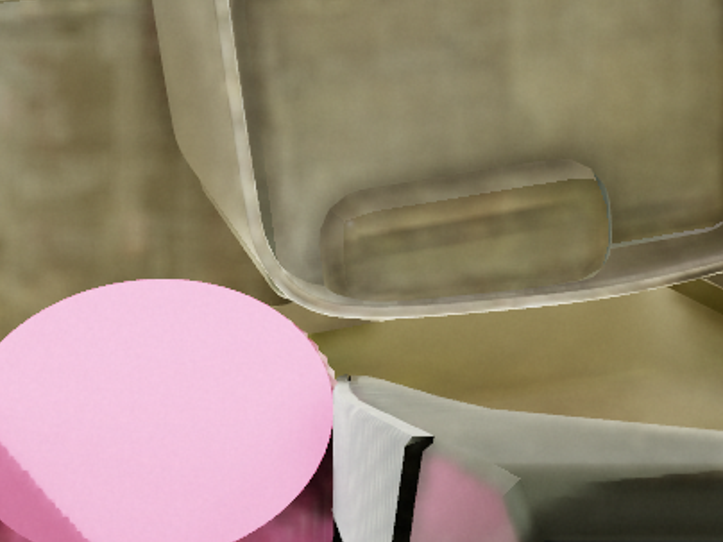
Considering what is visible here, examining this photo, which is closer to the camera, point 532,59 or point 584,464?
point 584,464

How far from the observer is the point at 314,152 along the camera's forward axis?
36.0 cm

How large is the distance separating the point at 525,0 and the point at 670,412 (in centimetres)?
15.2

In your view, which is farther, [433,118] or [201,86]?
[201,86]

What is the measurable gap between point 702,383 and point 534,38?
154 mm

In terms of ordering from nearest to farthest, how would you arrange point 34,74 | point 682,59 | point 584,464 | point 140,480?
point 584,464 < point 140,480 < point 682,59 < point 34,74

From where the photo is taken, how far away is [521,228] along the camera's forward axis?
361 mm

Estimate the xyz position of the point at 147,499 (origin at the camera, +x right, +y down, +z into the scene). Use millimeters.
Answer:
(-15, 16, 91)

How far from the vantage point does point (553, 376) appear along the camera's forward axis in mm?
479

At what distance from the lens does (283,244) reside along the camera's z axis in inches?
14.37

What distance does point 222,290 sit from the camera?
10.7cm

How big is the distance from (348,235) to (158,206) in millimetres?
233

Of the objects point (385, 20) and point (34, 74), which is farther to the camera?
point (34, 74)

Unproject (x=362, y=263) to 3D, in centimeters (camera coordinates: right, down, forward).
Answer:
(0.0, -0.2, 35.4)

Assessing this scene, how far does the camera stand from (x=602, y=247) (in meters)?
0.371

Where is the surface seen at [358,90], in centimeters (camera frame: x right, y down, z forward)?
(-0.1, -5.1, 35.9)

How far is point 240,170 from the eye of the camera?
33.6cm

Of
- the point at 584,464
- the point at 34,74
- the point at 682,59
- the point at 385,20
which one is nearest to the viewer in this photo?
the point at 584,464

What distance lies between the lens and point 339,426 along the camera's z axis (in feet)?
0.288

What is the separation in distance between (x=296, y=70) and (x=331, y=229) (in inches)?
1.77

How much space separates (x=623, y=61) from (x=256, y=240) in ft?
0.398

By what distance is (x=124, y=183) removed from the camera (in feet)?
1.849
